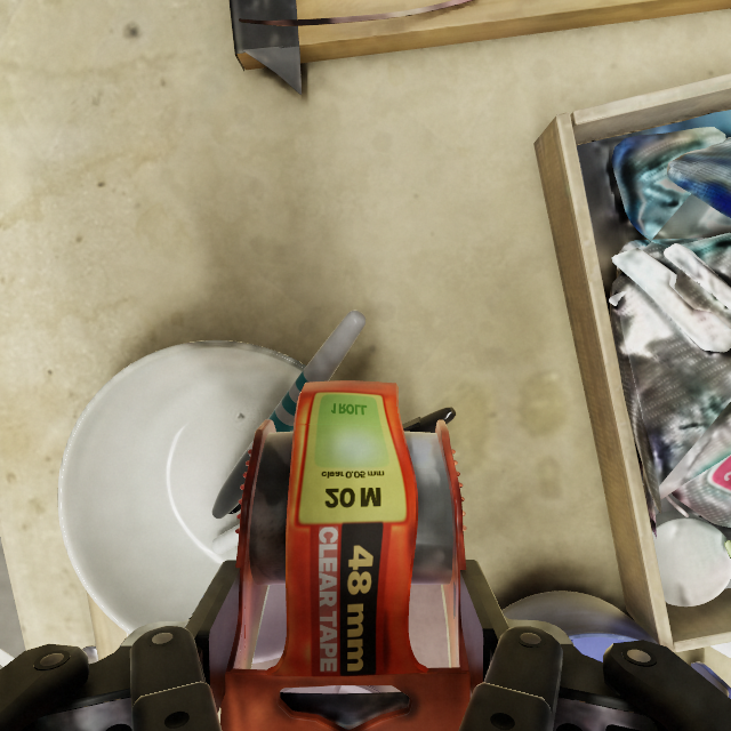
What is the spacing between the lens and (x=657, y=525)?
10.28 inches

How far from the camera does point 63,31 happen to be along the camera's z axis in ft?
0.907

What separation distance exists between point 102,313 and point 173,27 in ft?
0.476

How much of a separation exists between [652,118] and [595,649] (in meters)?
0.261

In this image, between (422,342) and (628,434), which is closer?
(628,434)

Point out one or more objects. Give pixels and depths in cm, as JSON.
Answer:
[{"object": "tray", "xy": [624, 462], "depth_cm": 24.7}, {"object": "plastic packaging", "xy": [668, 402], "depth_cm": 23.6}]

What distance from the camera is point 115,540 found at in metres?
0.264

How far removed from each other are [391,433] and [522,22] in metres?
0.217

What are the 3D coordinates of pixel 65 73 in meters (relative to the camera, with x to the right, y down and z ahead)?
(-0.149, -0.145, 0.278)

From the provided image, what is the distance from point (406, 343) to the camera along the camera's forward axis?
284 millimetres

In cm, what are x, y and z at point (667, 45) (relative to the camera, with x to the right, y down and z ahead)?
(14.4, -15.3, 26.8)

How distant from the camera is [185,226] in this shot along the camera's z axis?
0.282 metres

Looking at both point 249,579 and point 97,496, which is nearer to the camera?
point 249,579

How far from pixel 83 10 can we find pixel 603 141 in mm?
258

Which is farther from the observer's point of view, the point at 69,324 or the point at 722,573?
the point at 69,324

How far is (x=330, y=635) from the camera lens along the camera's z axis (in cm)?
12.9

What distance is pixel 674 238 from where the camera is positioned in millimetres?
259

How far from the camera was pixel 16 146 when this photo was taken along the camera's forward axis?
282 millimetres
